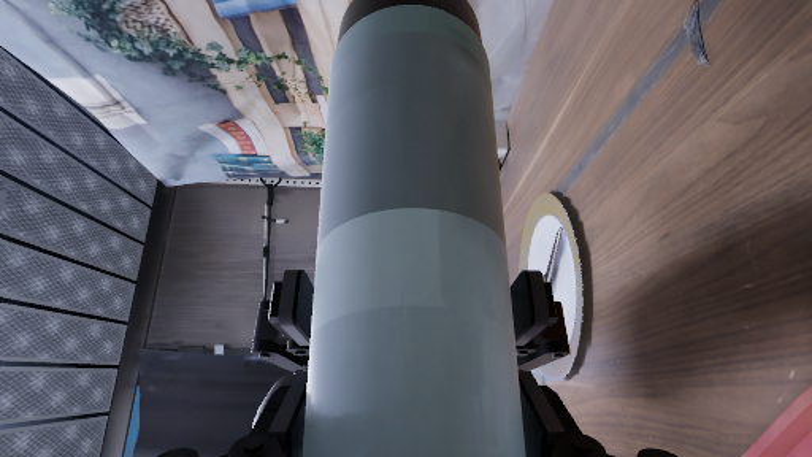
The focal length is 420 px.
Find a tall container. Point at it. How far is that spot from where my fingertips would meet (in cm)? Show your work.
Where the fingertips would meet: pixel (414, 393), depth ≈ 15.7 cm
Tall container: pixel (408, 256), depth ≈ 13.2 cm
Forward = object depth − fingertip depth = 13.2 − 15.7 = -2.5 cm
Right of the fingertips ≈ -0.2 cm
Down from the fingertips ≈ -5.2 cm
Straight-line distance = √(forward² + right² + down²) = √((-2.5)² + (-0.2)² + (-5.2)²) = 5.8 cm
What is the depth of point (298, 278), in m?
0.159
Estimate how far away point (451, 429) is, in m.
0.108
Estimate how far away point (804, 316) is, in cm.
22.5
